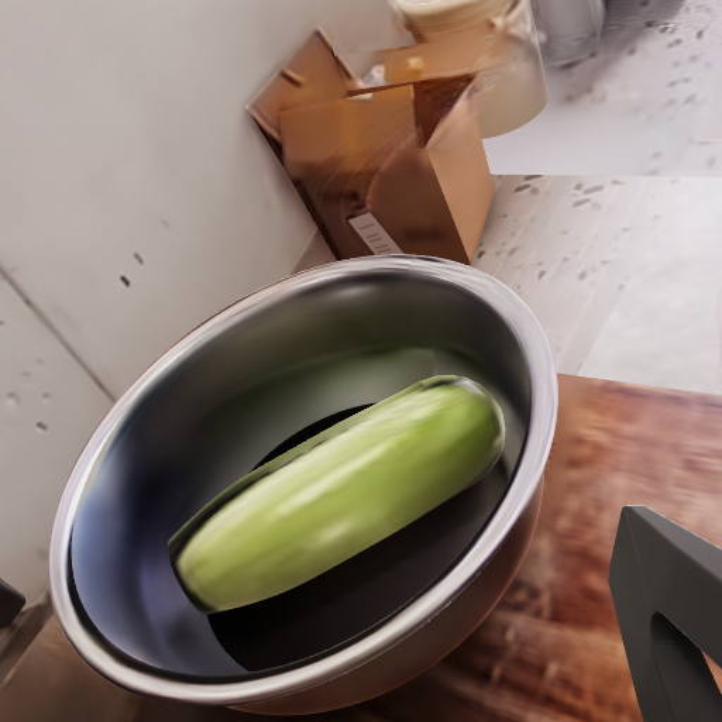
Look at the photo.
Prompt: Lateral offset direction of the spot at pixel <470, 292> relative to the TCP: left or right?
A. right
B. left
Response: A

Prompt: How far does the spot at pixel <529, 518> sit to either side of the jaws?
A. left: 9.4 centimetres
B. right: 9.4 centimetres
Response: B

Prompt: How much reach is still needed along the approach axis to get level with the whole green gourd?
A. 35.2 centimetres
B. 23.5 centimetres
Response: B

Prompt: The gripper must shift which way to line up with the spot at pixel <241, 532>, left or right?
A. left
B. right
Response: A

Prompt: how far is the spot at pixel <529, 518> in front of gripper along the direction its pointing
A. 36.6 centimetres
B. 68.5 centimetres
C. 128.1 centimetres
D. 19.6 centimetres
Response: D

